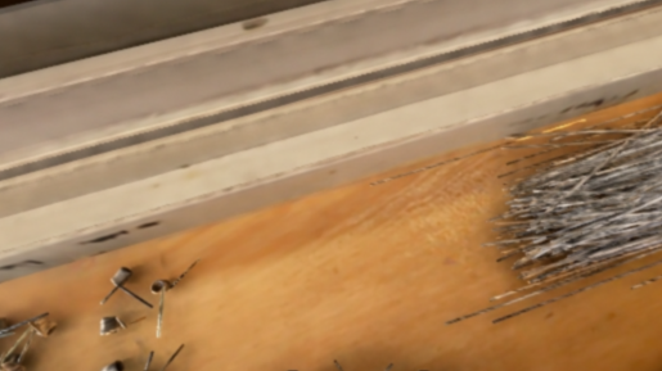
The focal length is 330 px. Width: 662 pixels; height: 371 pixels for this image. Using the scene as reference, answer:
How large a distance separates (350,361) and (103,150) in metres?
0.097

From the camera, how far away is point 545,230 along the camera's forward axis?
101 millimetres

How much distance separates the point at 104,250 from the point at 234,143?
0.054 m

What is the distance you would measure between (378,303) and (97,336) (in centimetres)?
8.7

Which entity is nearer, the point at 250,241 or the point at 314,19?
the point at 314,19

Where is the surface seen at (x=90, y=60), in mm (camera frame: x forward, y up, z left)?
(75, 27, 52)

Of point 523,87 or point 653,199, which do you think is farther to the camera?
point 523,87

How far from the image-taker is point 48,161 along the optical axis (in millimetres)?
100

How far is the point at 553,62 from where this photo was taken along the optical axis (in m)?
0.122

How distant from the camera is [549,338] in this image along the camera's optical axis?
0.095 m

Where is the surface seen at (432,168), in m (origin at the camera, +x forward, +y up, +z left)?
(0.116, 0.006, -0.037)

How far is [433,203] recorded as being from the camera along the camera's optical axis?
0.111 meters

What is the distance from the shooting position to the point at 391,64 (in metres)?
0.095

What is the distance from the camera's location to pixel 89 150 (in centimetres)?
10.0

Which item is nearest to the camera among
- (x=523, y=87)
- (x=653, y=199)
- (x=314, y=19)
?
(x=314, y=19)

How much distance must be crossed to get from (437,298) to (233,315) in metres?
0.065

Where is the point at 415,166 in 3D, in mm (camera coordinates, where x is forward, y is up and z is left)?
(116, 7, -31)

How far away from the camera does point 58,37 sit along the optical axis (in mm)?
91

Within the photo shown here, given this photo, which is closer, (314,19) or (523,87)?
(314,19)

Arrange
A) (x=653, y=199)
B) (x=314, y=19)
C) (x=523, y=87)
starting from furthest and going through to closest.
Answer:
(x=523, y=87)
(x=653, y=199)
(x=314, y=19)

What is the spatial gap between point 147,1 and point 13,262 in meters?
0.083

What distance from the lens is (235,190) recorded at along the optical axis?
3.81 inches

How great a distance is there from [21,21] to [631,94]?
0.186 m
